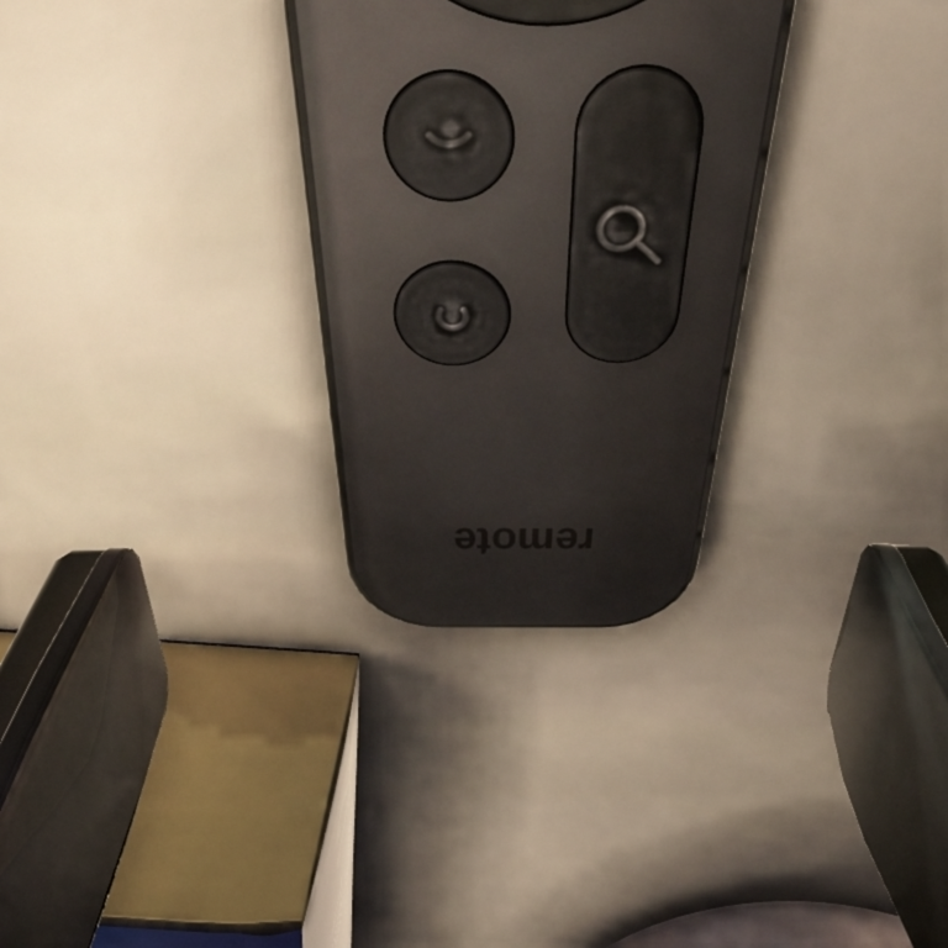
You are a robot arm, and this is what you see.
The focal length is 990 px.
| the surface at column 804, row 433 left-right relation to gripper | Right. |
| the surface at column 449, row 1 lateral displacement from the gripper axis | Left 0.005 m. |
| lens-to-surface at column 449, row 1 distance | 0.091 m. |
